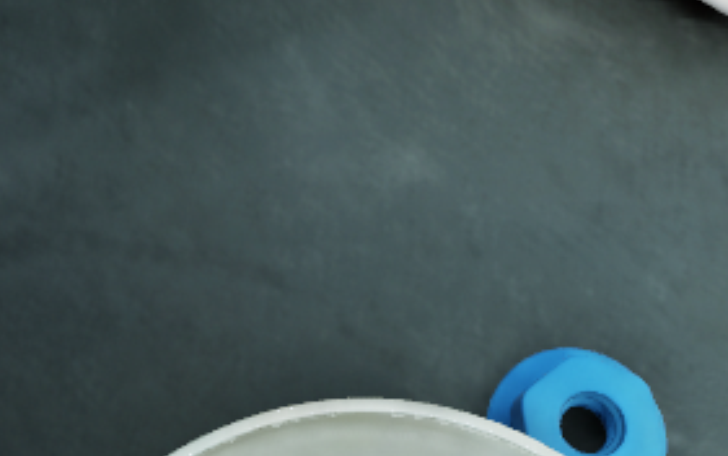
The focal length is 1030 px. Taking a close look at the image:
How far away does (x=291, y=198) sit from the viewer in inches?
8.66

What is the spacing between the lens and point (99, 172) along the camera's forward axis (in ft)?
0.719

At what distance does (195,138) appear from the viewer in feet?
0.733

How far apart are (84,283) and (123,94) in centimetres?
4.5

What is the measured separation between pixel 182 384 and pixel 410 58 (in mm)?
89

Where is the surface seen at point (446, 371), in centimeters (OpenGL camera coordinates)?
(1.6, -2.9, -20.9)

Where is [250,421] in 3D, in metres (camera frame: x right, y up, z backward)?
(-0.018, -0.030, -0.158)

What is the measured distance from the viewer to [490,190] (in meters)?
0.224

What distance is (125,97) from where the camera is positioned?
0.226 metres

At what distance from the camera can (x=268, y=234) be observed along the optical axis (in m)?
0.217

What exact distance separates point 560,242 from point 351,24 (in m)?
0.068

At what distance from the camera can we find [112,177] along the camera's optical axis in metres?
0.219

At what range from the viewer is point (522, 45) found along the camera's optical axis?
23.7 cm

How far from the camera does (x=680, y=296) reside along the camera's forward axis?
21.8 centimetres

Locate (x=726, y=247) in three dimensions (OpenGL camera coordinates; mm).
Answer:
(75, -4, -222)
